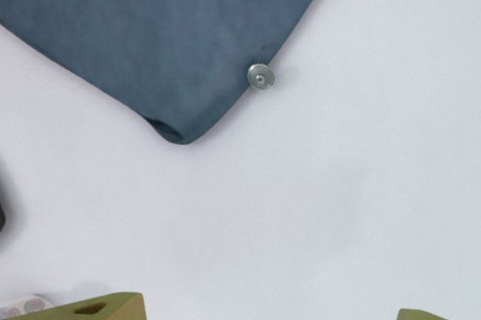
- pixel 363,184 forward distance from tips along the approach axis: 168 millimeters
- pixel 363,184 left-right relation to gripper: right
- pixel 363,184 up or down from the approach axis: down
